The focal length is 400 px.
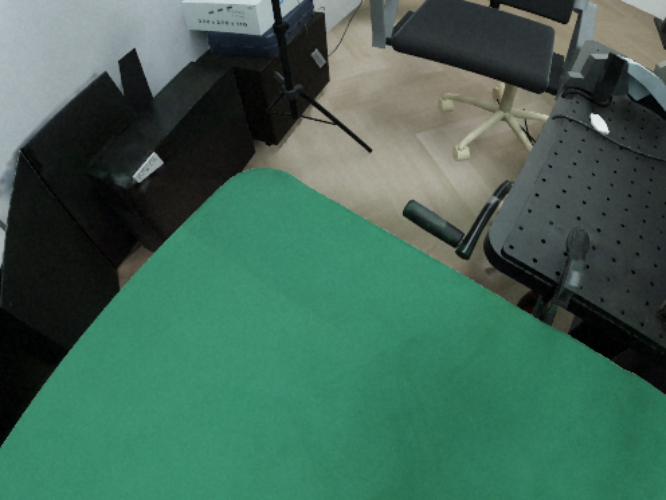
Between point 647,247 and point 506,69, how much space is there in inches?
33.28

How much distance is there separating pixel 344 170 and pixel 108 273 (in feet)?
2.996

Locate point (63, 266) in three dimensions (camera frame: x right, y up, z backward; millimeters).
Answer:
(-711, -41, -903)

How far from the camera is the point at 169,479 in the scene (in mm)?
316

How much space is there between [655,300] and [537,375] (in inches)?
7.42

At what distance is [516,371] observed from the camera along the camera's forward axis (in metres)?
0.348

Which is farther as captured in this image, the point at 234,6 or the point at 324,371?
the point at 234,6

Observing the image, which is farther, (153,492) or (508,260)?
(508,260)

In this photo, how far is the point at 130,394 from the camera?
0.360 metres

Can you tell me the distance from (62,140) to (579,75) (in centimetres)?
120.5

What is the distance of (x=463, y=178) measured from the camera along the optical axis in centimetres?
141.0

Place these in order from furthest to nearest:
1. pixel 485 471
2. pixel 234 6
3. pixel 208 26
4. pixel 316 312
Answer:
pixel 208 26, pixel 234 6, pixel 316 312, pixel 485 471

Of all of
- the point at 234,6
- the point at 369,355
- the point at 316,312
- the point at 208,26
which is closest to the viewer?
the point at 369,355

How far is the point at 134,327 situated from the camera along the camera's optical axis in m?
0.398

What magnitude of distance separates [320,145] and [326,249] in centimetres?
117.7

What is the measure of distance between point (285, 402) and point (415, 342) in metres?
0.135

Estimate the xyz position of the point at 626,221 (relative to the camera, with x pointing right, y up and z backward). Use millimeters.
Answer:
(371, 38, -417)

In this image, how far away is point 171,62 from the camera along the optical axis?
1.239m

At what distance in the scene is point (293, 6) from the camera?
1.227 meters

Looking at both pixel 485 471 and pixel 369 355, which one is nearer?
pixel 485 471

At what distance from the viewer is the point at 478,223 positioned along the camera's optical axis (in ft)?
1.440

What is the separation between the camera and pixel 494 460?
0.998 ft

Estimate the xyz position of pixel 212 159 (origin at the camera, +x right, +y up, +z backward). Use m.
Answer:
(-0.400, 0.298, -1.276)
